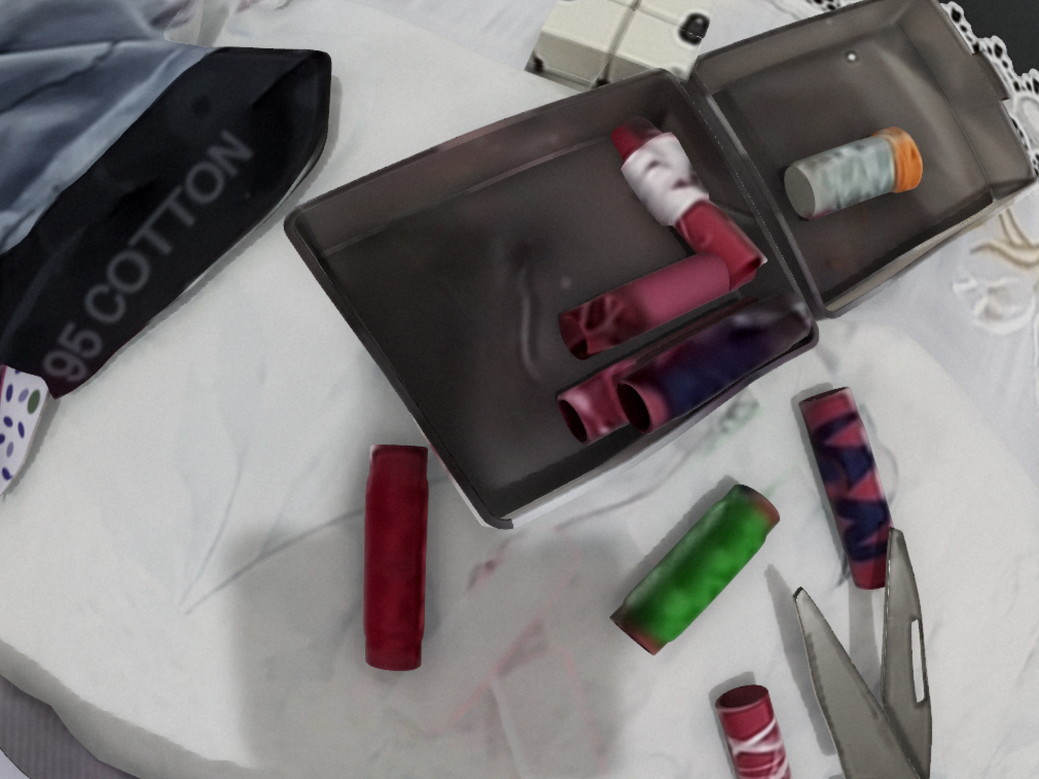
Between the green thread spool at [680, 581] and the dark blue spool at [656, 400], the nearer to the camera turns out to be the dark blue spool.
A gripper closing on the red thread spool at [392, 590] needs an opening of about 16 mm.
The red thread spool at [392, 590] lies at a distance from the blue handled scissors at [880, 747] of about 147 mm.
